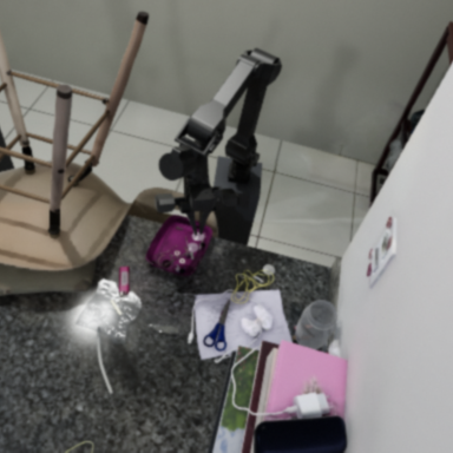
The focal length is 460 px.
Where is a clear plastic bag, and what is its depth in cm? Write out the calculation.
Pixel: (94, 314)
Edges: (89, 300), (130, 321)
Span in the image = sqrt((130 - 89)**2 + (321 - 300)**2) = 46 px
Physical span ~ 10.9 cm
Distance = focal length * physical span / span in the image = 460 * 10.9 / 46 = 109.0 cm
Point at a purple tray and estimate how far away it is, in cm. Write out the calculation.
Pixel: (156, 247)
Edges: (155, 233), (202, 257)
Span in the image = sqrt((202 - 155)**2 + (257 - 233)**2) = 53 px
Physical span ~ 13.5 cm
Distance = focal length * physical span / span in the image = 460 * 13.5 / 53 = 117.2 cm
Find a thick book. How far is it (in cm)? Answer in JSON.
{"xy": [263, 401], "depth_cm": 83.8}
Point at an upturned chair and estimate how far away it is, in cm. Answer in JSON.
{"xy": [133, 45], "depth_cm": 101.3}
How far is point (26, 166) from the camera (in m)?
1.170
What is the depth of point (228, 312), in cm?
110.4
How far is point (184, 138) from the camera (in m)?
0.962
